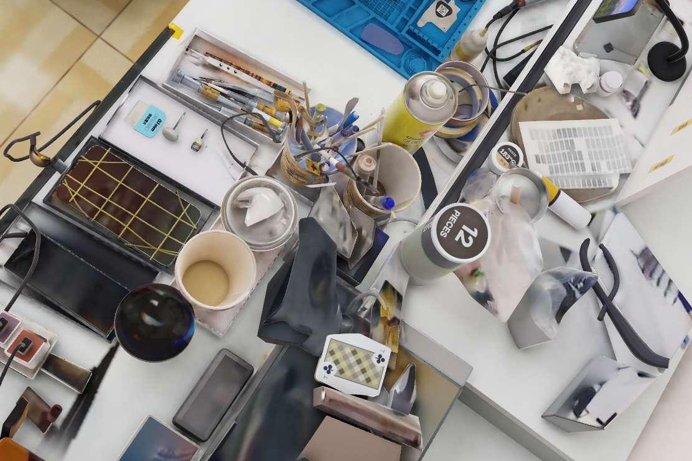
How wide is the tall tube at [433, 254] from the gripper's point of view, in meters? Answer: Roughly 0.064 m.
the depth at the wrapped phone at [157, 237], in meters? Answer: Its depth is about 1.284 m.
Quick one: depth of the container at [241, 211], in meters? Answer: It's roughly 1.185 m from the lens.
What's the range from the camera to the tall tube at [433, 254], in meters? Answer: Estimated at 1.144 m.
